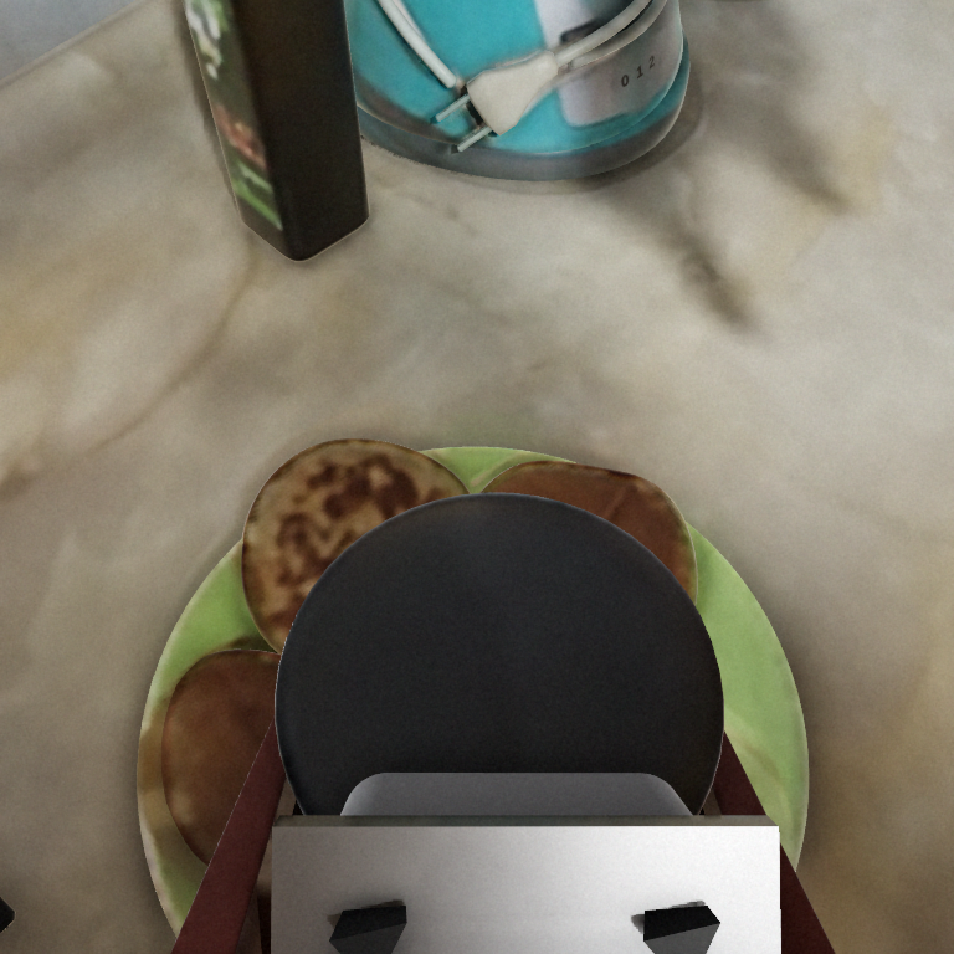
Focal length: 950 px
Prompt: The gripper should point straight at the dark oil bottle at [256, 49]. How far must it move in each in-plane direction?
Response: 3.2 in to the left; 4.3 in up.

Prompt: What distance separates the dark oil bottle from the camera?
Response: ~13.3 in.

